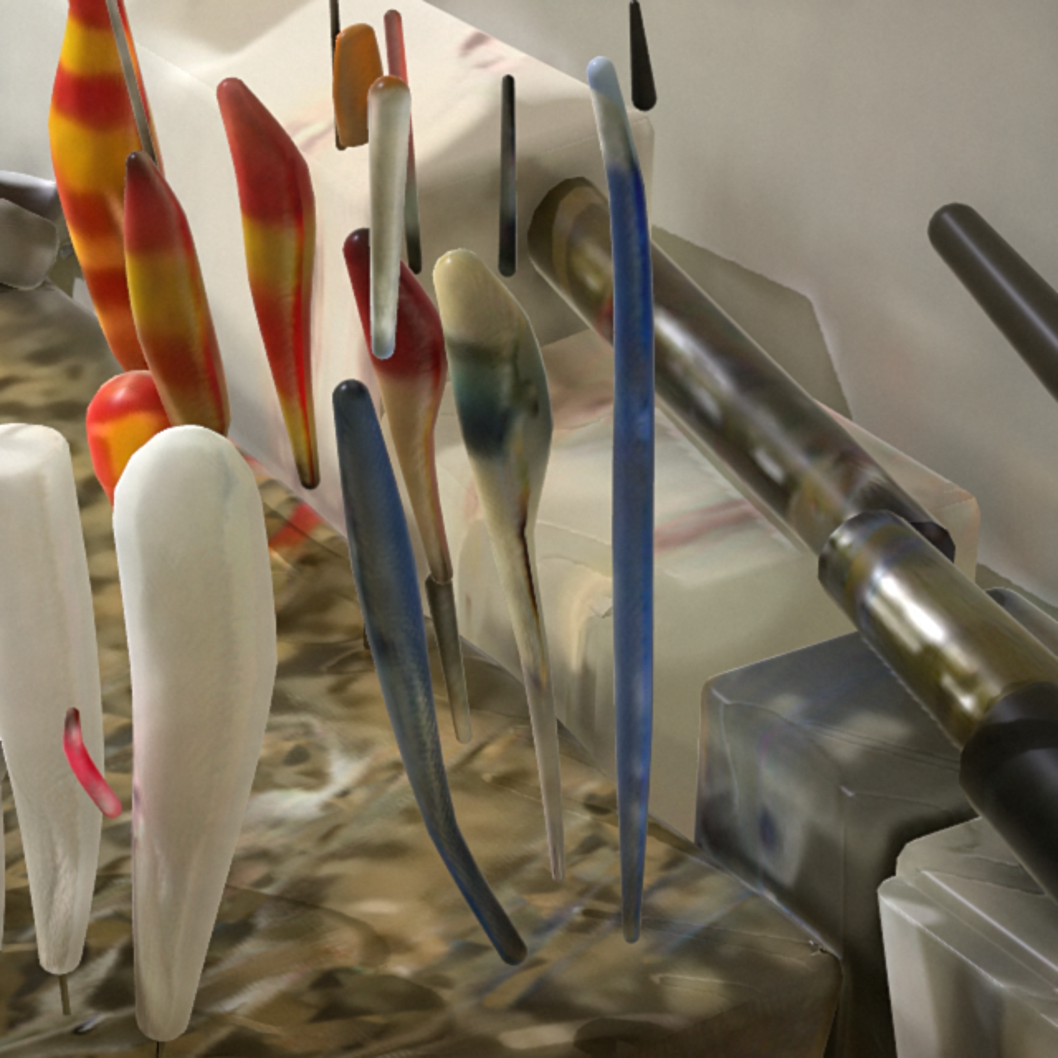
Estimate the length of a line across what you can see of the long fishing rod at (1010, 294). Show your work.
True span ≈ 1.0 cm
Opposite edges: (986, 314), (1038, 272)
Span in pixels = √((1038 - 986)² + (314 - 272)²) = 67 px
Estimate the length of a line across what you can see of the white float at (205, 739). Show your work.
True span ≈ 1.7 cm
Opposite edges: (134, 743), (264, 737)
Span in pixels = √((264 - 134)² + (743 - 737)²) = 130 px
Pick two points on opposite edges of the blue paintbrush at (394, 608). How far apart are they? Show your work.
True span ≈ 8.1 cm
Opposite edges: (333, 390), (486, 935)
Span in pixels = √((486 - 333)² + (935 - 390)²) = 566 px
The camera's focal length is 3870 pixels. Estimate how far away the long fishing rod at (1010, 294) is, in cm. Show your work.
Depth = focal length × true span / span in pixels = 3870 × 1.0 / 67 = 57.8 cm
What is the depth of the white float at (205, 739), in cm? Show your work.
Depth = focal length × true span / span in pixels = 3870 × 1.7 / 130 = 50.6 cm
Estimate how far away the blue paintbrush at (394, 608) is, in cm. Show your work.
Depth = focal length × true span / span in pixels = 3870 × 8.1 / 566 = 55.4 cm
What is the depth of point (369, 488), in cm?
51.4
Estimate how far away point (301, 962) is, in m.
0.55
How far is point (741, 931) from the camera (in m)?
0.56
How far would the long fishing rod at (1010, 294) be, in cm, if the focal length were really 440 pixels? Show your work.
Depth = focal length × true span / span in pixels = 440 × 1.0 / 67 = 6.6 cm
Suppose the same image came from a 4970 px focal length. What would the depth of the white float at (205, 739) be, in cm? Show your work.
Depth = focal length × true span / span in pixels = 4970 × 1.7 / 130 = 65.0 cm
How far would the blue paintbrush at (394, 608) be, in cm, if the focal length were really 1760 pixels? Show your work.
Depth = focal length × true span / span in pixels = 1760 × 8.1 / 566 = 25.2 cm
